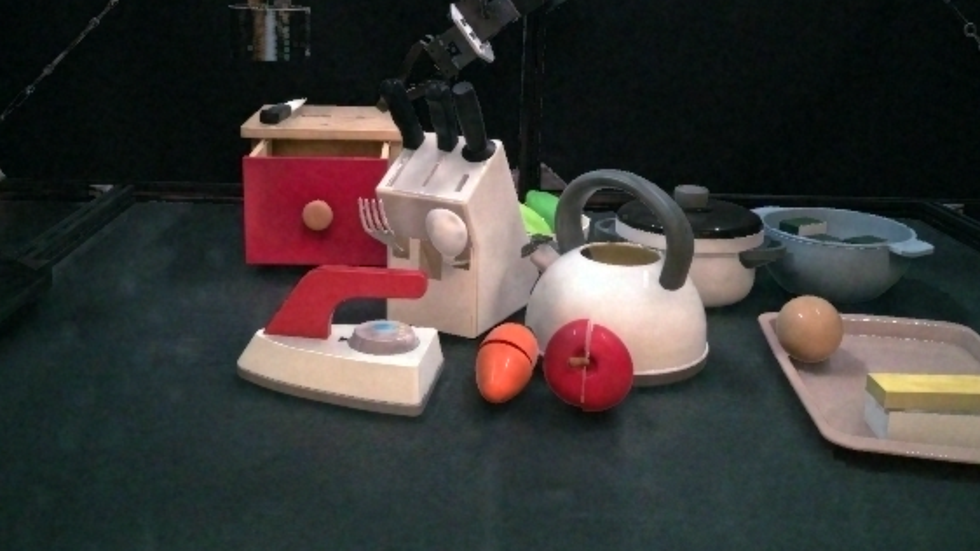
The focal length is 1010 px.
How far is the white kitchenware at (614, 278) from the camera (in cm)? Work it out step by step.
Actual size ≈ 9.8 cm
Edges: (537, 284), (688, 274)
Size in pixels = √((688 - 537)² + (284 - 274)²) = 151 px
Depth = focal length · actual size / size in pixels = 1010 · 9.8 / 151 = 65.5 cm
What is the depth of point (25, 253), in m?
0.823
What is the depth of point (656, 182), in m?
1.097
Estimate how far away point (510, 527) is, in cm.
46.7
